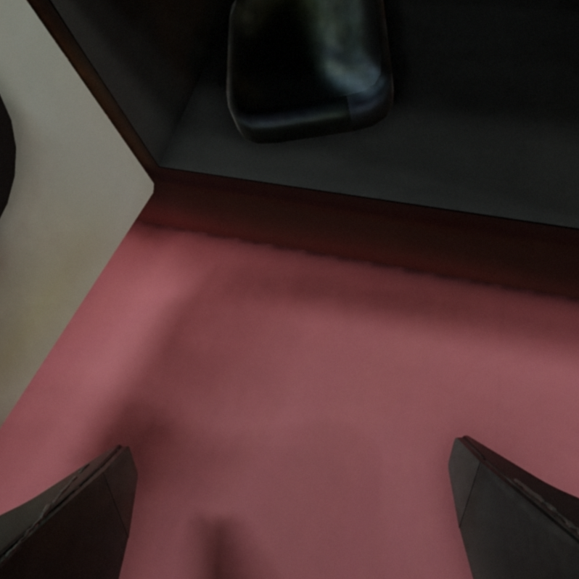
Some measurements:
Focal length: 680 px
[request] Depth of the point at 434,263 from the viewer? I need it in inches. Roughly is fine. Return JSON.
[reply] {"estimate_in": 7}
[request] Could you check which is nearer to the camera, the point at 396,533 or the point at 102,407? Return JSON.
[reply] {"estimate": "point at 396,533"}
[request] The point at 531,487 is how far from the camera? I need it in inches. Roughly is fine. Return JSON.
[reply] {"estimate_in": 4}
[request] How far is the point at 481,162 from me, looking through this camera? I need it in inches. Roughly is fine. Return JSON.
[reply] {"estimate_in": 7}
[request] what is distance of the point at 514,403 to the camera
I need it in inches. Roughly is fine. Return JSON.
[reply] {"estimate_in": 7}
[request] From where this photo was taken, how far away is the point at 504,70? I need it in inches. Roughly is fine. Return JSON.
[reply] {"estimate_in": 7}
